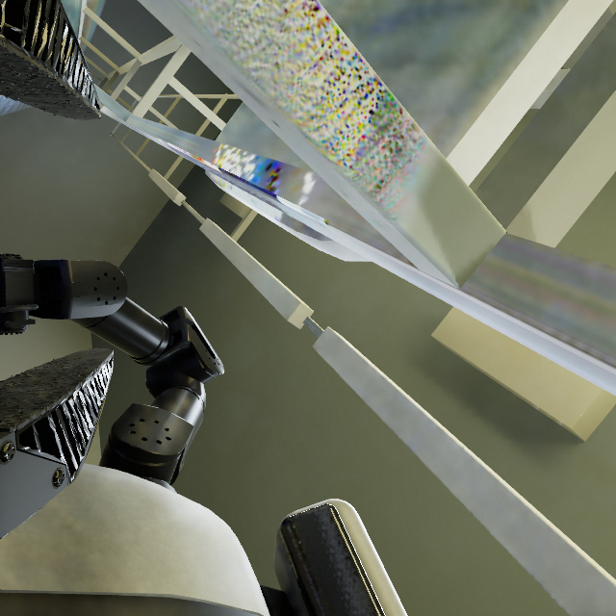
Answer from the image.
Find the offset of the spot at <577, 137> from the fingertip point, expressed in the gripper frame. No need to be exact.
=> 0.21 m right, 0.05 m up, 0.10 m forward
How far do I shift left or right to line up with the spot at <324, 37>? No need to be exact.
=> 0.08 m right
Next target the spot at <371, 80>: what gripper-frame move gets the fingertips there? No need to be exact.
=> 0.10 m right, 0.06 m up, 0.03 m forward
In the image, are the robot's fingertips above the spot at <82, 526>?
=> yes
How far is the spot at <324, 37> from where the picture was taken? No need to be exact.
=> 0.19 m
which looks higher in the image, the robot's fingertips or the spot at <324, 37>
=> the spot at <324, 37>
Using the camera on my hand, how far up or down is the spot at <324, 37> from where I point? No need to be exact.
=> 0.08 m up
